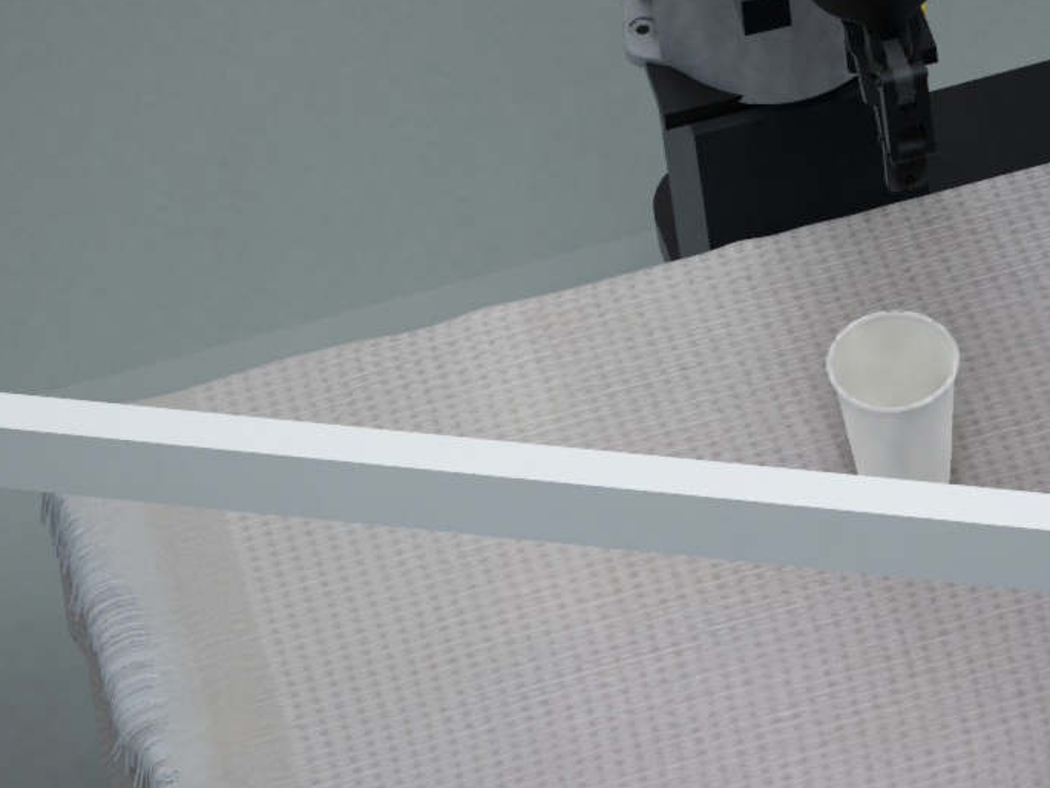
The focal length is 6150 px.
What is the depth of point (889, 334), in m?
3.47
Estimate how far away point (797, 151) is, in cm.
373.3
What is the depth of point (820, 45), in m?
3.68
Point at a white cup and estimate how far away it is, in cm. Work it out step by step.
Position in the image: (918, 364)
Opposite edges: (835, 390), (953, 399)
Apparent span = √((953 - 835)² + (399 - 390)²) = 118 px
Actual span ≈ 6.8 cm
Depth = focal length × actual span / apparent span = 6150 × 6.8 / 118 = 354.4 cm
